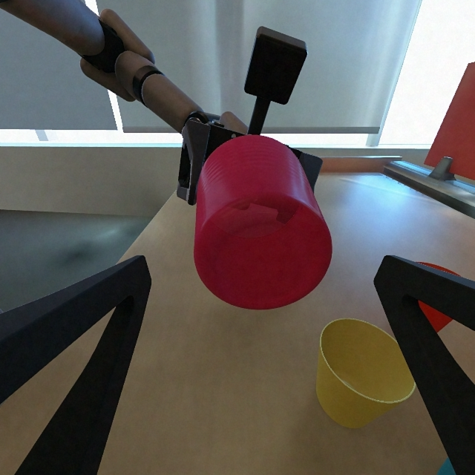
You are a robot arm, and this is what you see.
true distance the pink plastic cup @ (254, 218) to the yellow plastic cup @ (364, 353) ... 10 inches.
the pink plastic cup @ (254, 218) aperture needed ... 2 inches.
greater camera distance (the pink plastic cup @ (254, 218), the yellow plastic cup @ (364, 353)) ... The yellow plastic cup.
